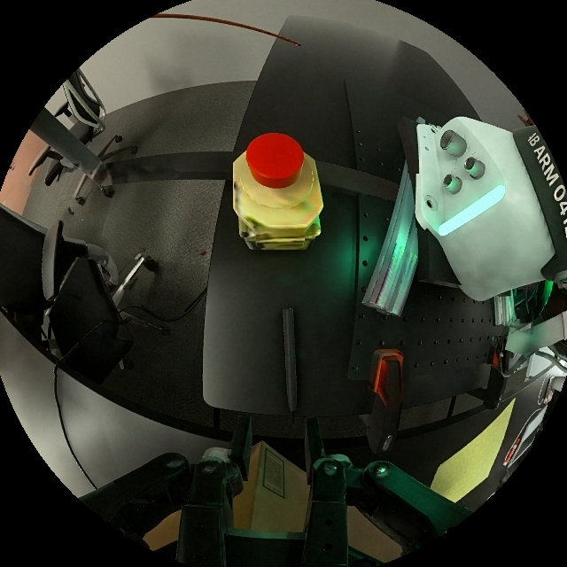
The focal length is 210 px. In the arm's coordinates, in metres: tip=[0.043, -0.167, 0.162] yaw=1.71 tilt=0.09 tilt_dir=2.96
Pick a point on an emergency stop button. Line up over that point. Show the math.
Emergency stop button: pixel (275, 220)
Where the gripper would land: (279, 378)
Error right in the picture ~ -0.004 m
Error up in the picture ~ 0.129 m
Picture right, in the arm's axes = (cos(yaw), sin(yaw)) = (cos(1.71), sin(1.71)) = (-0.139, 0.990)
Picture up, in the arm's axes = (-sin(yaw), cos(yaw)) = (-0.990, -0.139)
Move = error right * picture right + error up * picture up = -0.004 * (-0.139, 0.990) + 0.129 * (-0.990, -0.139) = (-0.127, -0.022) m
Goal = tip + move = (0.043, -0.167) + (-0.127, -0.022) = (-0.084, -0.189) m
Distance to move = sqrt((-0.127)**2 + (-0.022)**2) = 0.129 m
Lined up to begin with (within 0.02 m)? 0.129 >= 0.02, so no
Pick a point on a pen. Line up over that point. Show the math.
Pen: pixel (291, 396)
Where the gripper would land: (279, 378)
Error right in the picture ~ 0.011 m
Error up in the picture ~ -0.016 m
Picture right, in the arm's axes = (cos(yaw), sin(yaw)) = (cos(1.71), sin(1.71)) = (-0.139, 0.990)
Picture up, in the arm's axes = (-sin(yaw), cos(yaw)) = (-0.990, -0.139)
Move = error right * picture right + error up * picture up = 0.011 * (-0.139, 0.990) + (-0.016) * (-0.990, -0.139) = (0.014, 0.013) m
Goal = tip + move = (0.043, -0.167) + (0.014, 0.013) = (0.057, -0.154) m
Distance to move = sqrt(0.014**2 + 0.013**2) = 0.019 m
Lined up to begin with (within 0.02 m)? 0.019 < 0.02, so yes
